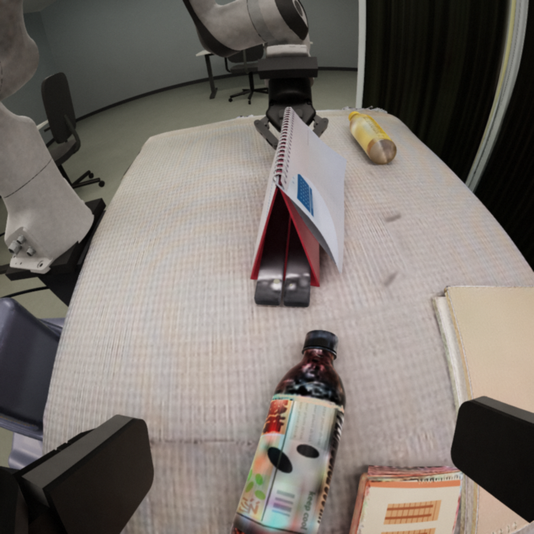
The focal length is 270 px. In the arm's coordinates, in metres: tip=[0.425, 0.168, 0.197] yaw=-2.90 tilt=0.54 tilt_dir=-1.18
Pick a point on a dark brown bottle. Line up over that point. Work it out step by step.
Dark brown bottle: at (282, 457)
Going straight down, the gripper lands at: (300, 448)
Offset right in the picture ≈ -0.012 m
Offset up in the picture ≈ -0.006 m
Picture right, in the arm's axes = (cos(yaw), sin(yaw)) = (cos(-2.90), sin(-2.90)) = (-0.971, -0.239)
Picture up, in the arm's axes = (-sin(yaw), cos(yaw)) = (0.239, -0.971)
Move = offset right × picture right + offset up × picture up = -0.012 × (-0.971, -0.239) + (-0.006) × (0.239, -0.971) = (0.010, 0.009) m
Target = tip + move = (0.425, 0.168) + (0.010, 0.009) = (0.435, 0.177) m
Length of the move = √(0.010² + 0.009²) = 0.013 m
Lined up before the move (within 0.02 m)? 0.013 < 0.02, so yes
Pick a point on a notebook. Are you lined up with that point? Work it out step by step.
Notebook: at (444, 322)
Going straight down, the gripper lands at: (300, 448)
Offset right in the picture ≈ 0.167 m
Offset up in the picture ≈ 0.106 m
Picture right, in the arm's axes = (cos(yaw), sin(yaw)) = (cos(-2.90), sin(-2.90)) = (-0.971, -0.239)
Picture up, in the arm's axes = (-sin(yaw), cos(yaw)) = (0.239, -0.971)
Move = offset right × picture right + offset up × picture up = 0.167 × (-0.971, -0.239) + 0.106 × (0.239, -0.971) = (-0.137, -0.143) m
Target = tip + move = (0.425, 0.168) + (-0.137, -0.143) = (0.288, 0.025) m
Length of the move = √((-0.137)² + (-0.143)²) = 0.198 m
Lined up (within 0.02 m)? 0.198 ≥ 0.02, so no
